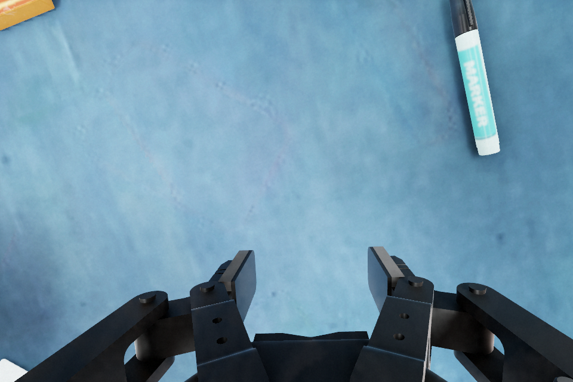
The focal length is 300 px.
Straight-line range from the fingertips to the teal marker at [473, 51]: 221 millimetres.
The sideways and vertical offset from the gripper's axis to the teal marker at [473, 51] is 130 millimetres to the right and 134 millimetres up.
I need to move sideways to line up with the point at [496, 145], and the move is 156 millimetres to the right.
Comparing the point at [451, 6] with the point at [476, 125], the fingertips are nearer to the point at [476, 125].
